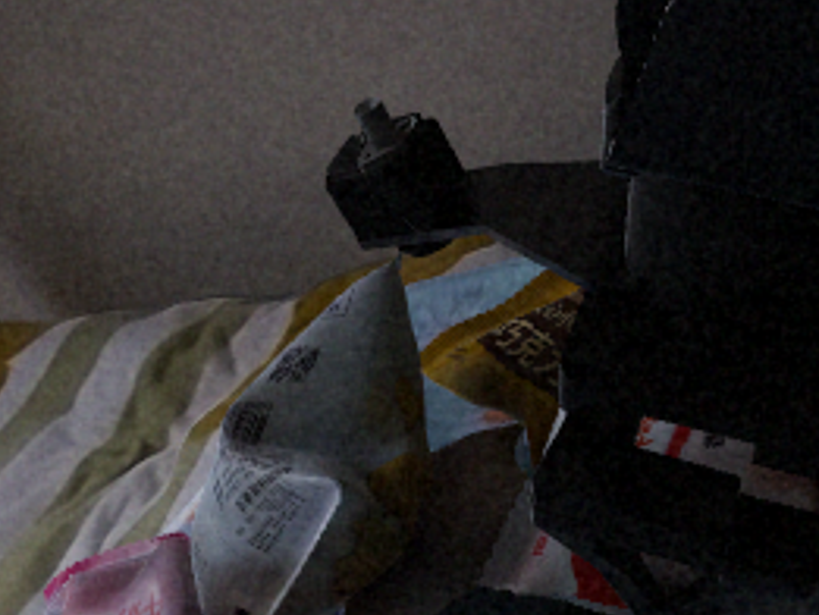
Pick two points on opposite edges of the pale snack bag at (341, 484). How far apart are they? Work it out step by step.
Real size ≈ 7.5 cm
Opposite edges: (246, 389), (404, 547)
Apparent size = √((404 - 246)² + (547 - 389)²) = 223 px
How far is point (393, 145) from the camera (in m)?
0.287
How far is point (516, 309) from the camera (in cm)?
47.9
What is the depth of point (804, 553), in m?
0.259
